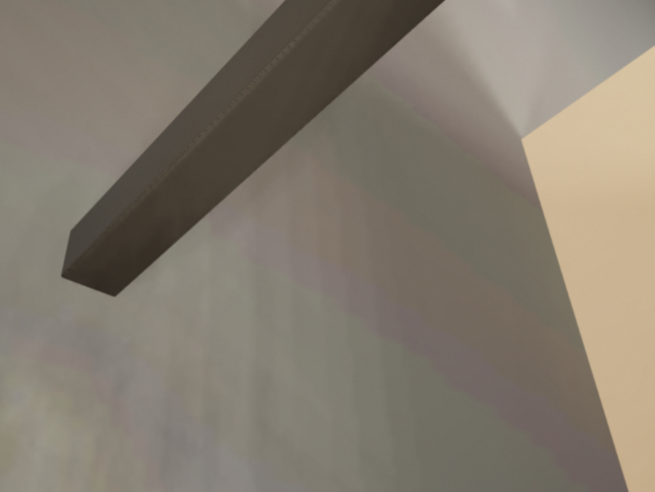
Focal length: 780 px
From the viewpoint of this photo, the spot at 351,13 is 535 millimeters away.
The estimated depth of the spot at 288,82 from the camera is 582 millimeters.
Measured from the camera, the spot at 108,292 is 794 millimeters away.
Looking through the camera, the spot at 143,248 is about 738 millimeters away.
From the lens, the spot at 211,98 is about 634 millimeters away.
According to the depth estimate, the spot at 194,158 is 643 millimeters from the camera.
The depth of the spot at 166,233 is 721 millimeters.
